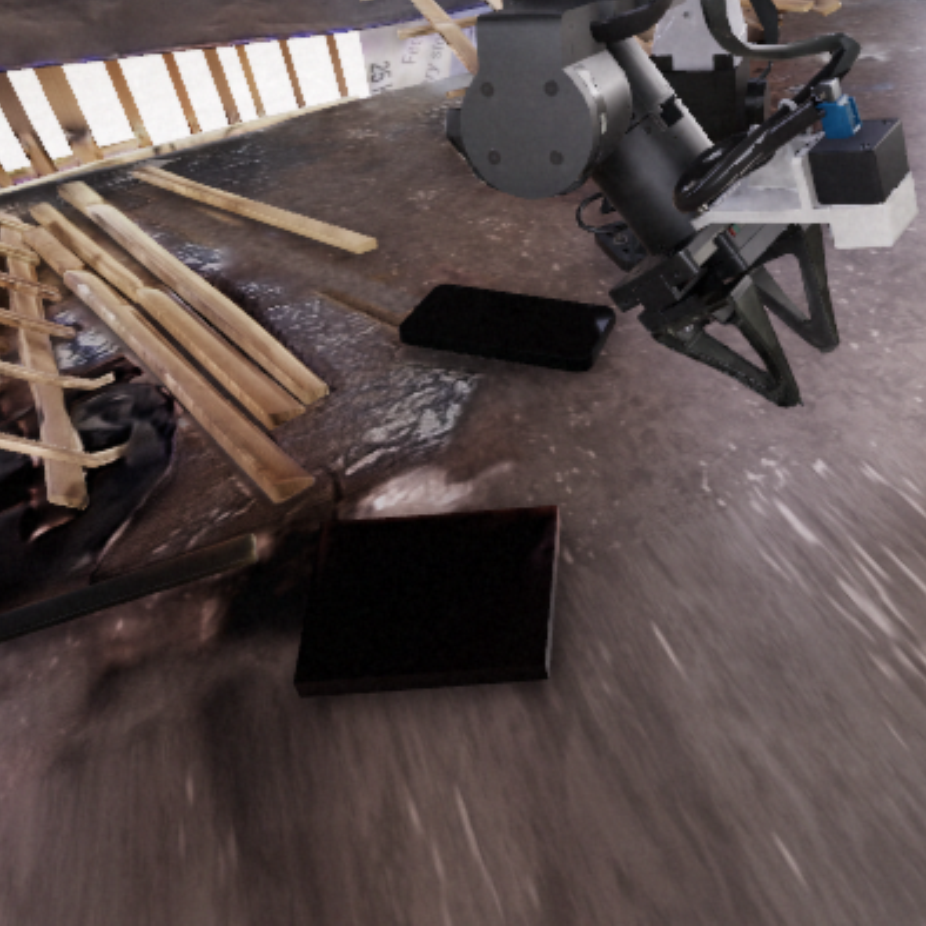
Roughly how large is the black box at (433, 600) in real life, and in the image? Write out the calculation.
True span: about 12.8 cm
Edges: (305, 610), (554, 592)
Apparent span = sqrt((554 - 305)^2 + (610 - 592)^2) = 250 px
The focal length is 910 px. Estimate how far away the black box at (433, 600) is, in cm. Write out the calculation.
Depth = focal length * true span / apparent span = 910 * 12.8 / 250 = 46.6 cm
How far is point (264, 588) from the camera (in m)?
0.50
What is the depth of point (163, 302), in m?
0.74
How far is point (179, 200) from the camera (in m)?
0.96
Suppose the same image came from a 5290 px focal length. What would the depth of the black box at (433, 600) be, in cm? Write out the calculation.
Depth = focal length * true span / apparent span = 5290 * 12.8 / 250 = 270.8 cm
